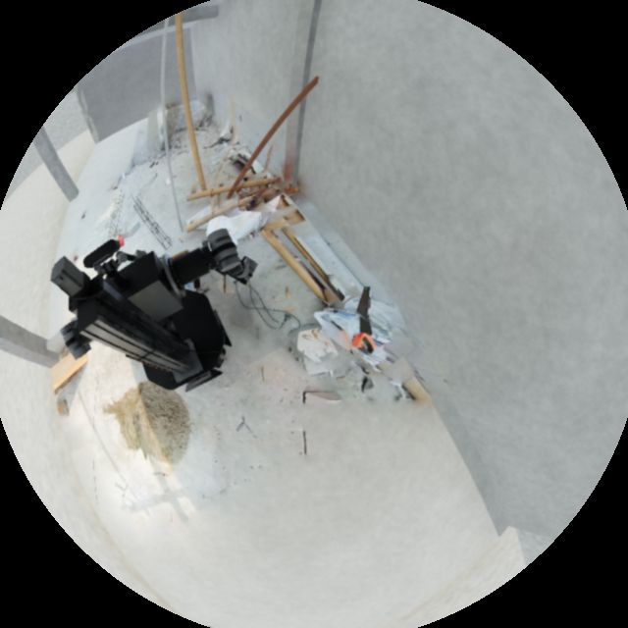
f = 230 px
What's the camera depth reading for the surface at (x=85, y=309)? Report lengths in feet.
1.2
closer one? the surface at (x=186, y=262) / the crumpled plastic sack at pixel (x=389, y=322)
surface at (x=186, y=262)
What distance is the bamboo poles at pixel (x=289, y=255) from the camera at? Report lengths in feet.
5.4
